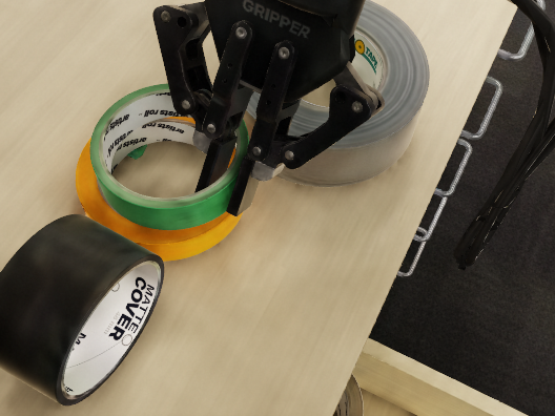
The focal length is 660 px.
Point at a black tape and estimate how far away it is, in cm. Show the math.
Pixel: (82, 284)
Opposite edges: (24, 382), (113, 231)
Apparent size = sqrt((113 - 24)**2 + (382 - 231)**2) = 175 px
Actual size ~ 8.4 cm
Depth = focal length * actual size / apparent size = 660 * 8.4 / 175 = 31.7 cm
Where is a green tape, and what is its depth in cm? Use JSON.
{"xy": [158, 97], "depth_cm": 40.9}
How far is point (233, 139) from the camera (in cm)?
38.5
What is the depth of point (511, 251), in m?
1.467
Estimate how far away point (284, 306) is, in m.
0.413
